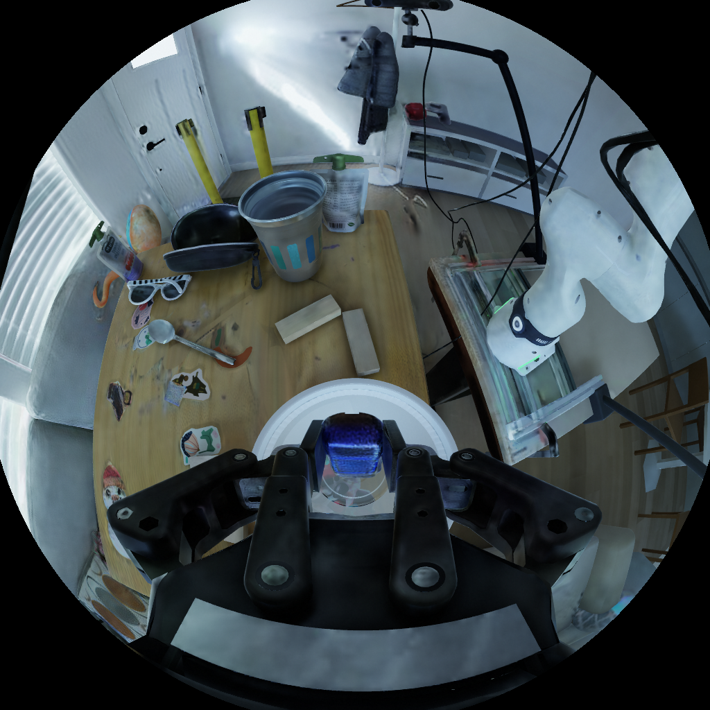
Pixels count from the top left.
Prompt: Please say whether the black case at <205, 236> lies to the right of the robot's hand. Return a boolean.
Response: False

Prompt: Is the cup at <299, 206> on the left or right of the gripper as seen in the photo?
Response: The answer is left.

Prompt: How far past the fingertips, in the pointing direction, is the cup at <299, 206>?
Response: Estimated 172 mm.

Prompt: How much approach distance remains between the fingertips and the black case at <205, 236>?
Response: Something like 228 mm.

